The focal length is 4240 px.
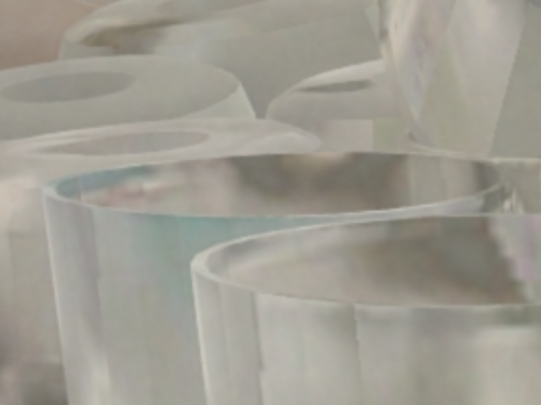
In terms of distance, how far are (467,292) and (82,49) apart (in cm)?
20.1

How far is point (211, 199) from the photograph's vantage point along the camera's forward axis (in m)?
0.58

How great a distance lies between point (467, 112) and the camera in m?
0.60

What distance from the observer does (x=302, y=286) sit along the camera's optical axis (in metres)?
0.52

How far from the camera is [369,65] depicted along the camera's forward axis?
0.66 meters

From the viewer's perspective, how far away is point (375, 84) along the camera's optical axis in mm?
644

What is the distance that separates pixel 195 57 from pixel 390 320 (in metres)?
0.24

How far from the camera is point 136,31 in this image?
70.5 cm

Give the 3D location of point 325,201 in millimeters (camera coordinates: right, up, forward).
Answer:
(7, 0, 580)

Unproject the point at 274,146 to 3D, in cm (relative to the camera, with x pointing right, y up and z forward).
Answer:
(0.1, 0.8, 59.6)

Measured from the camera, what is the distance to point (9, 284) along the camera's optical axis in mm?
588

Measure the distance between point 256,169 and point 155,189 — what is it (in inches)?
0.59

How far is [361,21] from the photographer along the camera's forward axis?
0.71 m

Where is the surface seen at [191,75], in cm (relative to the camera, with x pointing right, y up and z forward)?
(-1.2, 2.0, 66.6)

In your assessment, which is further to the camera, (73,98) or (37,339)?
(73,98)

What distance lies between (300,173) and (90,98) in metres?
0.09

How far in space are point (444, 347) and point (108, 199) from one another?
114 millimetres

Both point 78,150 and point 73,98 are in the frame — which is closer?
point 78,150

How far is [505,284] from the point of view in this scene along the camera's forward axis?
521 millimetres

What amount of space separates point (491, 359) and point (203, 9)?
27.7cm
